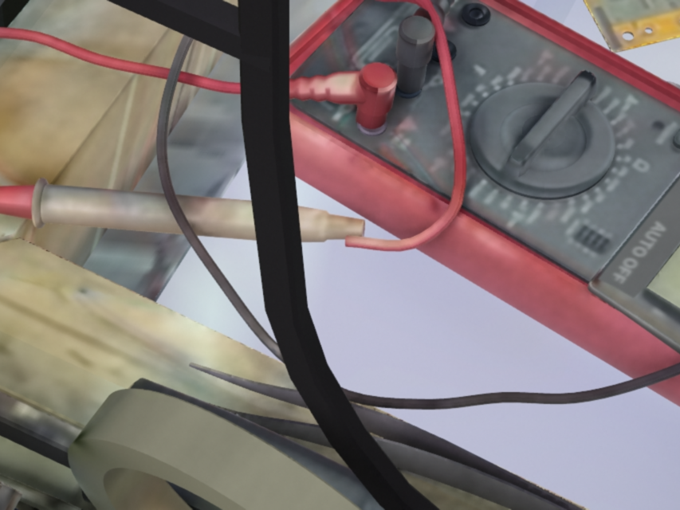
Query: Compute the norm of the vector from the surface at [309, 377] to the cylindrical rod at [149, 205].
Result: 22.4 cm
Query: is the camera less than 100 cm away from the surface at [371, 121]
Return a boolean.
Result: true
Query: i need the depth for the cylindrical rod at [149, 205]
Result: 70.2 cm
Query: closer to camera: the surface at [303, 66] or the surface at [261, 162]?
Result: the surface at [261, 162]
Query: checking depth order, the surface at [309, 377] or the surface at [539, 187] nearer the camera?
Result: the surface at [309, 377]
Query: Give me the depth of the surface at [486, 209].
Result: 69.2 cm
Query: Quick one: depth of the surface at [639, 261]?
Result: 68.1 cm
